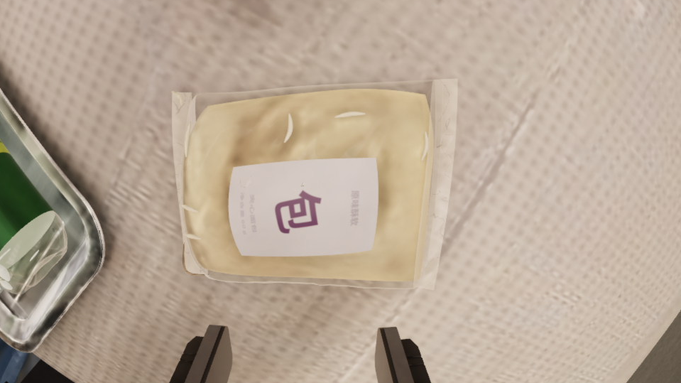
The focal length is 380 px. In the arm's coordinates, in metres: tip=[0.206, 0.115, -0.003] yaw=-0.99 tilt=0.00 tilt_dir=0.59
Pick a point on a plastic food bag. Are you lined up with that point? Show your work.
Plastic food bag: at (290, 192)
Where the gripper would land: (305, 283)
Gap right in the image ~ -0.006 m
Gap up in the image ~ 0.055 m
Image right, in the arm's axes = (cos(yaw), sin(yaw)) = (cos(-0.99), sin(-0.99)) = (0.549, -0.836)
Image up, in the arm's axes = (-sin(yaw), cos(yaw)) = (0.836, 0.549)
Move = gap right * image right + gap up * image up = -0.006 * (0.549, -0.836) + 0.055 * (0.836, 0.549) = (0.043, 0.035) m
New position = tip + move = (0.206, 0.115) + (0.043, 0.035) = (0.249, 0.150) m
Distance to move = sqrt(0.043**2 + 0.035**2) = 0.055 m
Lined up (within 0.02 m)? 0.055 >= 0.02, so no
